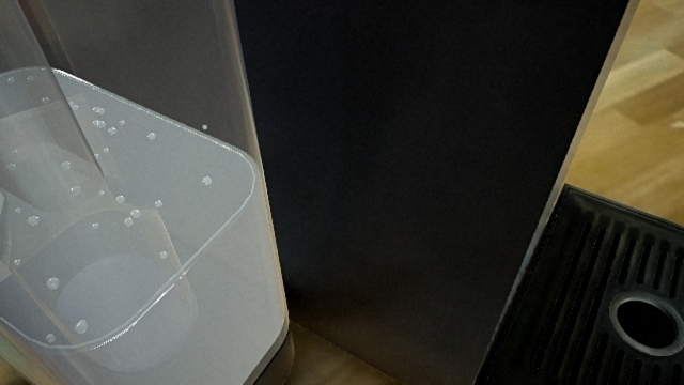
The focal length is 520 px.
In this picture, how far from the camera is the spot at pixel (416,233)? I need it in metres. Its depth is about 0.146 metres.
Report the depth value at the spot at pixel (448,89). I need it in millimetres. 108 millimetres, roughly.
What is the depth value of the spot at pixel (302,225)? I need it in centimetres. Somewhere near 17.6 centimetres.
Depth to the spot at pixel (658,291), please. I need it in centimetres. 21.3 centimetres, roughly.
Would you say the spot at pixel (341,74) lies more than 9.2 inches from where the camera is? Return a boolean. false
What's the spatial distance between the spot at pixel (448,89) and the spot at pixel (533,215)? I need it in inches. It comes to 1.4 inches.
